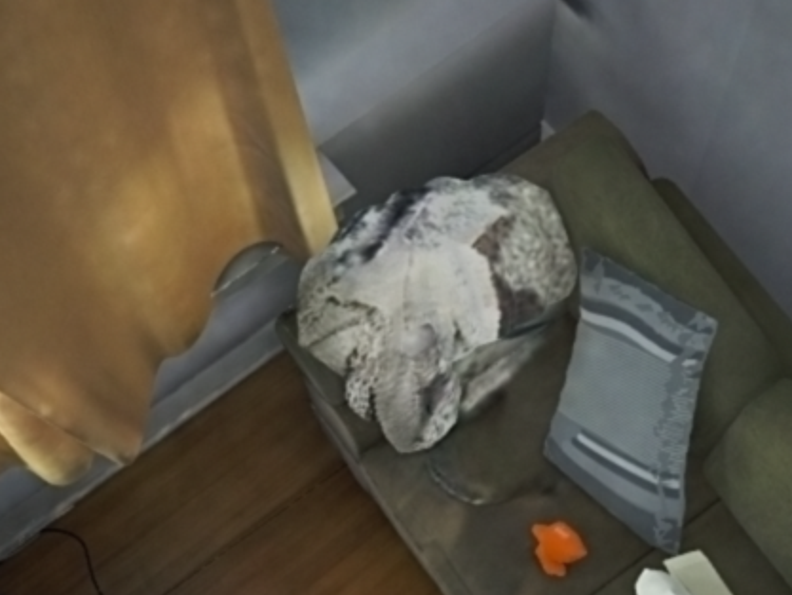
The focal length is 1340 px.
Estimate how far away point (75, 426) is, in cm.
227.3
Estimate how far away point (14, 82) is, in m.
1.68
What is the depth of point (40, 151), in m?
1.84
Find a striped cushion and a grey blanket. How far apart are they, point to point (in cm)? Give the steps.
Striped cushion: pixel (633, 384), depth: about 271.3 cm
Grey blanket: pixel (432, 293), depth: about 269.6 cm
Difference across the image: about 44.5 cm
Depth difference = 271.3 - 269.6 = 1.7 cm
Total distance = sqrt(difference across the image^2 + depth difference^2) = sqrt(44.5^2 + 1.7^2) = 44.5 cm
